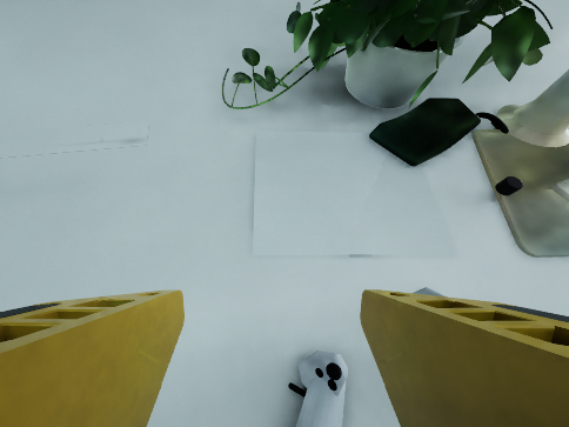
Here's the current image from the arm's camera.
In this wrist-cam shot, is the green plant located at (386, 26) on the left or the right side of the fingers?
right
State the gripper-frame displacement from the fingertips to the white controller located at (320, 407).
right 1.9 in, down 6.9 in, forward 3.9 in
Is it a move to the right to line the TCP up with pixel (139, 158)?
no
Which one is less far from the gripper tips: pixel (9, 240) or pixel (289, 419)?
pixel (289, 419)
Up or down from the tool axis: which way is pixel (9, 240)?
down
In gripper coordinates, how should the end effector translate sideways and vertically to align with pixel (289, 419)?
right 0.9 in, down 8.2 in
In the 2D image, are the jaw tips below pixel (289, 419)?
no
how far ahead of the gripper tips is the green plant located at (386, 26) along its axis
~11.2 in
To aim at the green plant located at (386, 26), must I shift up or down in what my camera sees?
up
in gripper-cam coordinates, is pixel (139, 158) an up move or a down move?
up
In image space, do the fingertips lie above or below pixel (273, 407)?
above
